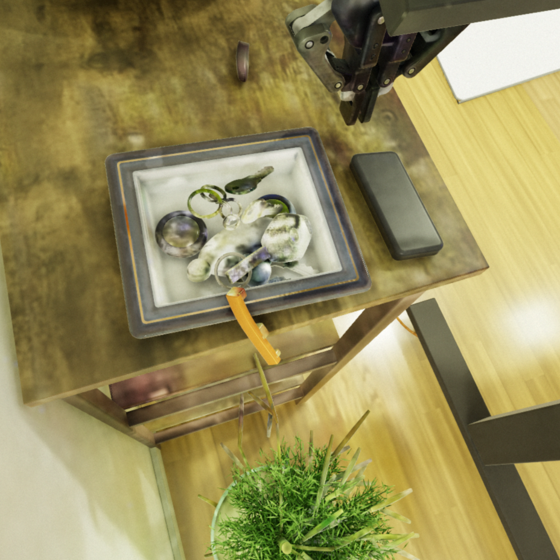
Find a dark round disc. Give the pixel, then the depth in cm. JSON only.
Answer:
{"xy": [183, 236], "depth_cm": 34.0}

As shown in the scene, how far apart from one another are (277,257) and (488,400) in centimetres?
97.9

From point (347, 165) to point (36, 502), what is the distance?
1.081 feet

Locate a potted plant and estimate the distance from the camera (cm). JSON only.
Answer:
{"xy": [265, 539], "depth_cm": 61.7}

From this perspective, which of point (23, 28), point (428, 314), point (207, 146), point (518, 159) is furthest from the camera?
point (518, 159)

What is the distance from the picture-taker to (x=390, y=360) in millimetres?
1133

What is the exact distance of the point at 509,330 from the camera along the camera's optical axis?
3.945ft

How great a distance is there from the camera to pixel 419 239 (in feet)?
1.191

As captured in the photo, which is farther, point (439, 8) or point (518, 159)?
point (518, 159)

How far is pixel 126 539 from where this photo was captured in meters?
0.506

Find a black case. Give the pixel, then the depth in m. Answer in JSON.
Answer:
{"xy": [389, 197], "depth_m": 0.375}

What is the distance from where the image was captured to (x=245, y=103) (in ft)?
1.356

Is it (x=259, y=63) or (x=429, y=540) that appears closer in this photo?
(x=259, y=63)

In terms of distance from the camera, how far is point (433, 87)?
1.503 m

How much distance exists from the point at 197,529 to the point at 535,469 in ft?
2.457

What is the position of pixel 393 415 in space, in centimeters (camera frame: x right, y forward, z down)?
(25.5, 108.2, 30.6)

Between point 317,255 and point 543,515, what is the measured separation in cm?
101.5

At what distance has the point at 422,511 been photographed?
101.0 cm

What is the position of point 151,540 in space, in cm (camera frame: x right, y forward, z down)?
(-18.1, 66.4, 36.7)

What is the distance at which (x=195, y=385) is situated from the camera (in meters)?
0.641
